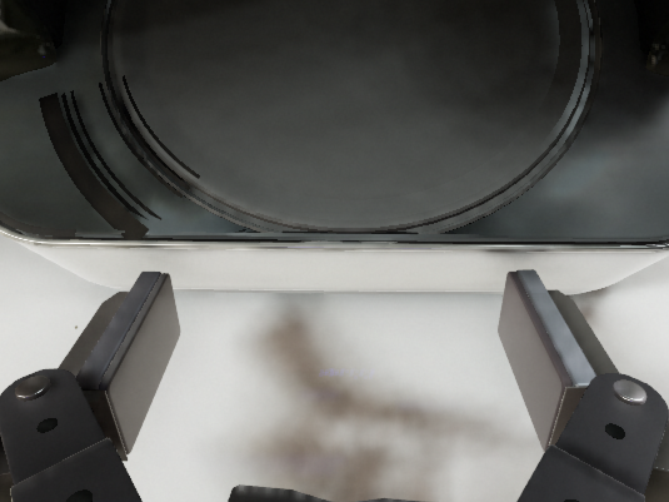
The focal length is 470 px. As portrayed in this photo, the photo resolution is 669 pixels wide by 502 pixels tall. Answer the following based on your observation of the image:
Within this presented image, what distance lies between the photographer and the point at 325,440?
0.471 ft

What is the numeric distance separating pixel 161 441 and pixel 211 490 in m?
0.021

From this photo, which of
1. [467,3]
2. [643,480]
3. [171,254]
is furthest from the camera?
[467,3]

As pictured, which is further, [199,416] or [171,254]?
[199,416]

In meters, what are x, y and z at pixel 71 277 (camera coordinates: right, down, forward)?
(-0.089, 0.009, 0.163)

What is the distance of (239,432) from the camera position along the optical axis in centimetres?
14.5

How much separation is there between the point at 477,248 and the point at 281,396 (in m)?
0.077

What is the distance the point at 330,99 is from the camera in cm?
12.9

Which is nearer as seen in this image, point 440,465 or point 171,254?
point 171,254

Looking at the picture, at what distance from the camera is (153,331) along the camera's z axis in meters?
0.109

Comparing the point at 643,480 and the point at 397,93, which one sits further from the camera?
the point at 397,93

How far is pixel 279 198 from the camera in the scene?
119mm

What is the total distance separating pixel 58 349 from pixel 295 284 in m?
0.081

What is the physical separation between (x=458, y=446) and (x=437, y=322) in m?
0.037

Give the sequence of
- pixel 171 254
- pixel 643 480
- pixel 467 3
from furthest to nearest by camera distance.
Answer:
pixel 467 3 > pixel 171 254 > pixel 643 480

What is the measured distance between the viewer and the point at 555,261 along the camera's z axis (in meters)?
0.118

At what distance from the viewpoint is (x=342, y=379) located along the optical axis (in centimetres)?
14.9

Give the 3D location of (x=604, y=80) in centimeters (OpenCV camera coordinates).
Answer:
(7.6, -4.8, 12.9)

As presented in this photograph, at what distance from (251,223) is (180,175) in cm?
2.3

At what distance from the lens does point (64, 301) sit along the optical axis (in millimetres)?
160

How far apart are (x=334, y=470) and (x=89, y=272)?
90mm

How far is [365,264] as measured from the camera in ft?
0.403

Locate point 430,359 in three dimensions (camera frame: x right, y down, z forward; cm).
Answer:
(3.1, 3.5, 15.0)
